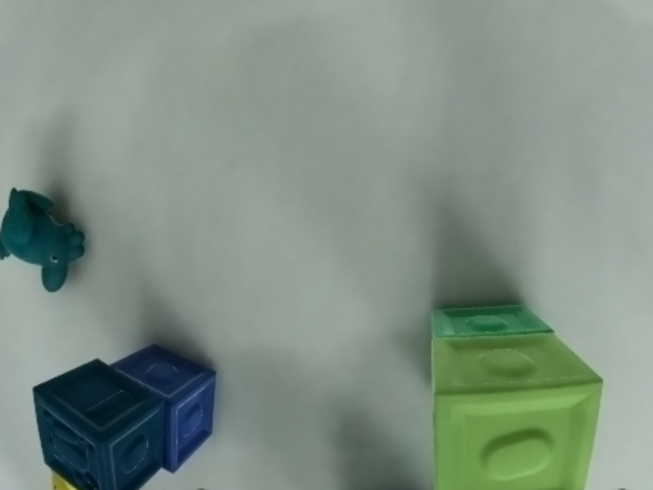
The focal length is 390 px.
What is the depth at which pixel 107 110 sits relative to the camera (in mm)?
254

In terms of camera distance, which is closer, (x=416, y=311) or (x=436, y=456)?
(x=436, y=456)

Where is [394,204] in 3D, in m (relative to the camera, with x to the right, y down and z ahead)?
(0.036, -0.022, 0.208)

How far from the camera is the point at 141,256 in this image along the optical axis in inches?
9.94

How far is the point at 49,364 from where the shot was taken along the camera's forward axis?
0.968 ft

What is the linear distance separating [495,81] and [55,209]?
0.34 m

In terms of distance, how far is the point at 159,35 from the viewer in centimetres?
24.0

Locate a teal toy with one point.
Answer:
[27,236]

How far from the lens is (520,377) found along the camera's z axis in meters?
0.11

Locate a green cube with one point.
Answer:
[462, 323]

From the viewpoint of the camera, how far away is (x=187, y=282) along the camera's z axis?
244 mm

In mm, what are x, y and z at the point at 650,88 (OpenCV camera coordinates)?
(192, -99, 163)

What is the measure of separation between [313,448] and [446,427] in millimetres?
158

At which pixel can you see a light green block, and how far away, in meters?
(498,437), 0.102 meters

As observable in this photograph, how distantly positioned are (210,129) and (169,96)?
0.149 ft

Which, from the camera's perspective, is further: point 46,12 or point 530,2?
point 46,12

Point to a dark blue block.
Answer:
(93, 446)

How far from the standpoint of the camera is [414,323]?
0.690 feet

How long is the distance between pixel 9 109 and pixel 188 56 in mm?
241

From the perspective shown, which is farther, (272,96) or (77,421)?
(272,96)

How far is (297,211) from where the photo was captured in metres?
0.22
